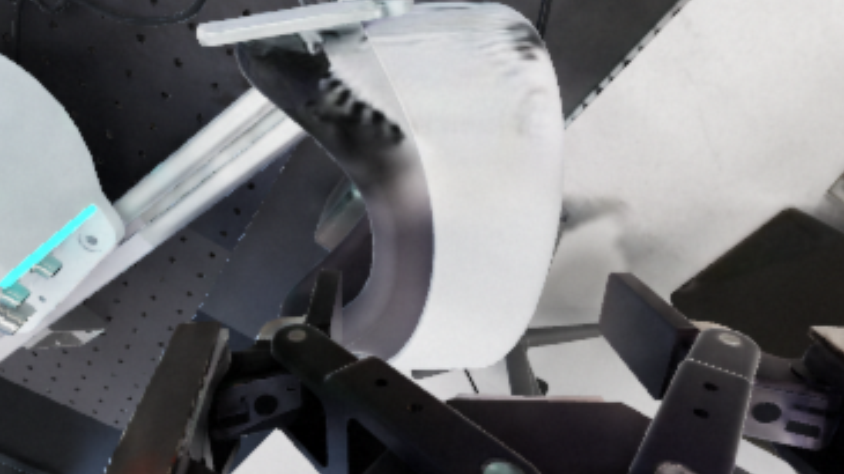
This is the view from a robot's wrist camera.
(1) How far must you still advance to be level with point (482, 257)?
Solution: ~2 cm.
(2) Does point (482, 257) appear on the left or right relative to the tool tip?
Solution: Right.
